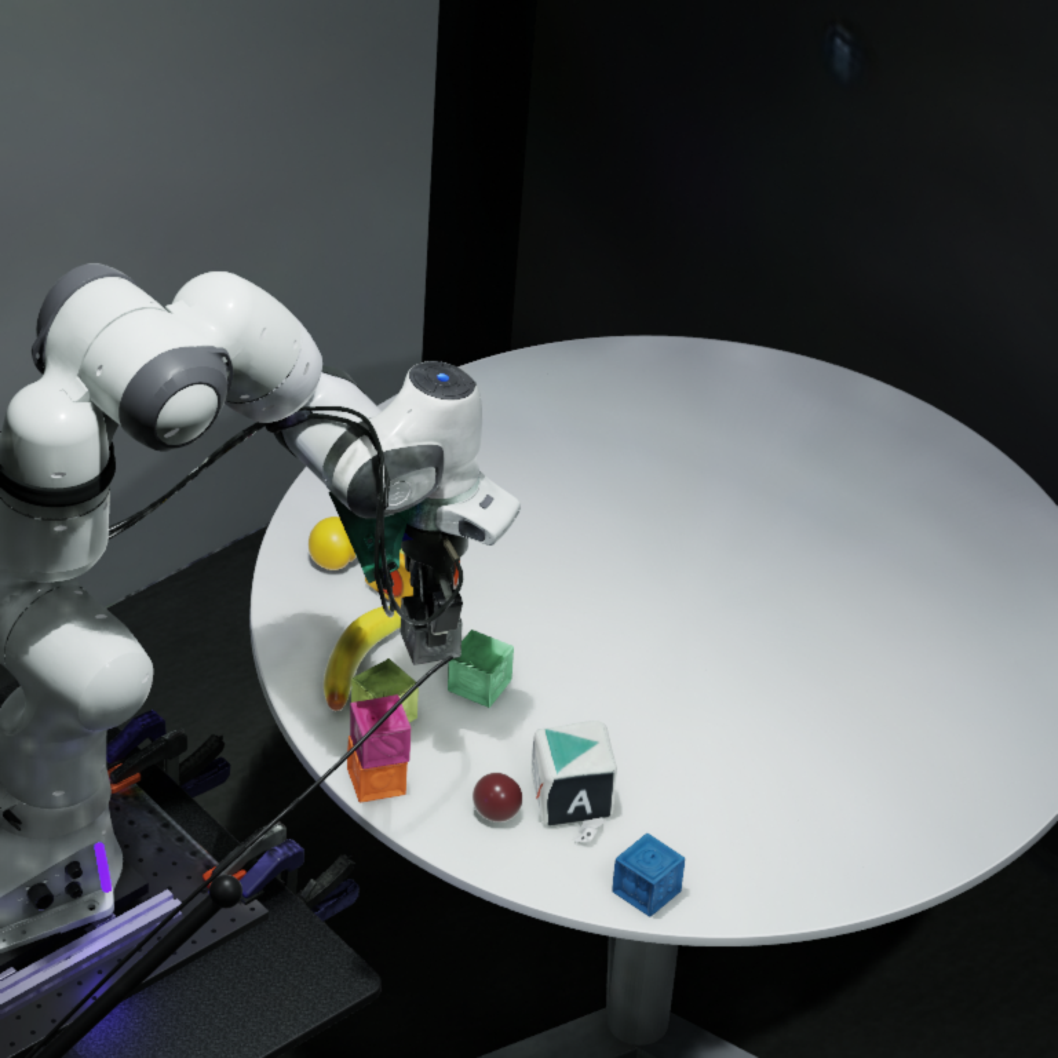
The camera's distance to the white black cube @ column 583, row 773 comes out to 4.41 m.
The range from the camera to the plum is 4.42 m.
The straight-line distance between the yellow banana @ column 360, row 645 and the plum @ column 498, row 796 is 0.29 m.
